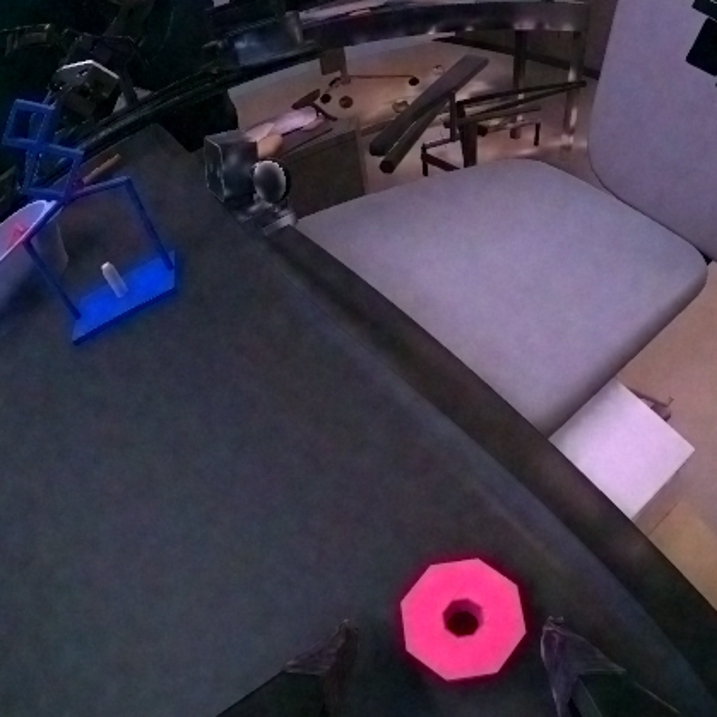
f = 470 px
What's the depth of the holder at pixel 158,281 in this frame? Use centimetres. around 27.6 centimetres
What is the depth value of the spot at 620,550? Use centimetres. around 12.9 centimetres
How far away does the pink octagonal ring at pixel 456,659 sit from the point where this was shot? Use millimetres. around 103 millimetres
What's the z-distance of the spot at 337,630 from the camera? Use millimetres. around 113 millimetres
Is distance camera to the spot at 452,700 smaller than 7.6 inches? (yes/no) yes
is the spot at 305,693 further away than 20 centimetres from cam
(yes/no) no
